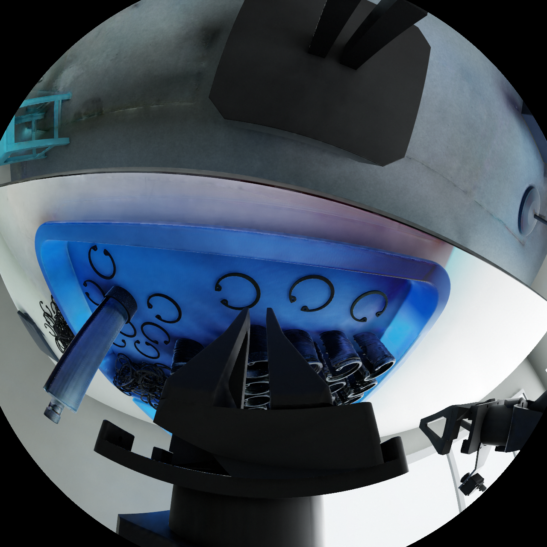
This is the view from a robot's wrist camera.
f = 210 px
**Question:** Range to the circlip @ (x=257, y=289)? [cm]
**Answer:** About 15.9 centimetres.

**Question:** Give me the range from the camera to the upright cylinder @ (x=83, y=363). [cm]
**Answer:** About 9.8 centimetres.

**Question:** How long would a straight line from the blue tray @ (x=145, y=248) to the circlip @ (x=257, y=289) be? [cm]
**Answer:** About 9.5 centimetres.

